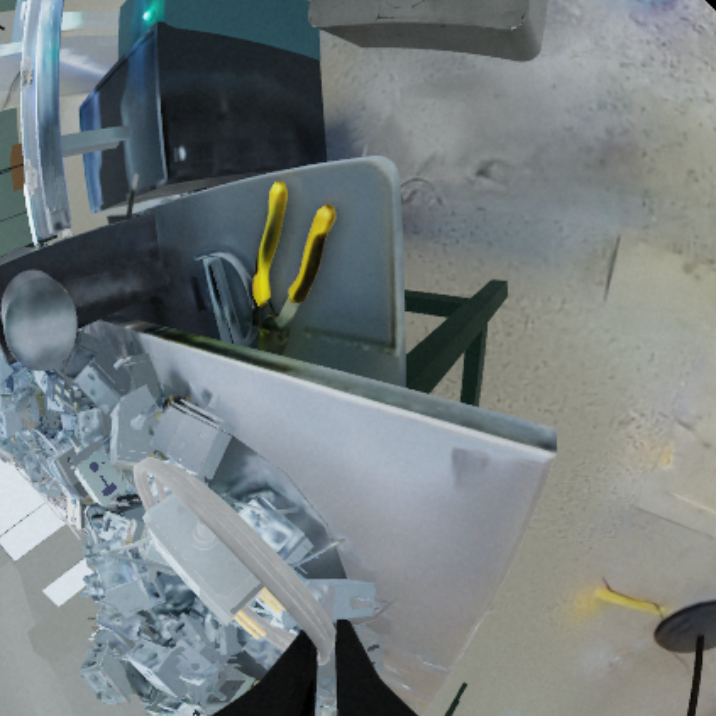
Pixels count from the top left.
<question>How much farther from the camera is the boxy grey component near column 104, row 473 than the electrical component near column 229, row 566? Give it in centimetres. Roughly is fine. Say it as you would aloud.</question>
<answer>nine centimetres</answer>
<question>Quick one: depth of the metal clamp near column 215, row 288? Give it in centimetres. Roughly is fine. Say it as you would aloud.</question>
<answer>twenty-nine centimetres</answer>
<question>How far off is the yellow pliers near column 276, row 335 from whoever took this picture? Give it in centimetres. Roughly is fine. Say it as you would aloud.</question>
<answer>twenty-seven centimetres</answer>
<question>If I'm looking through this camera, how far away is the grey conveyor near column 43, row 139? Give it in centimetres. Roughly is fine. Say it as you would aloud.</question>
<answer>forty centimetres</answer>
<question>How much more distant than the point at column 207, row 325 is the point at column 278, row 154? Give it in centimetres. Roughly is fine. Say it as you would aloud.</question>
<answer>fifty-one centimetres</answer>
<question>the depth at the point at column 93, row 682? Give it in centimetres. Roughly is fine. Say it as you would aloud.</question>
<answer>thirteen centimetres</answer>
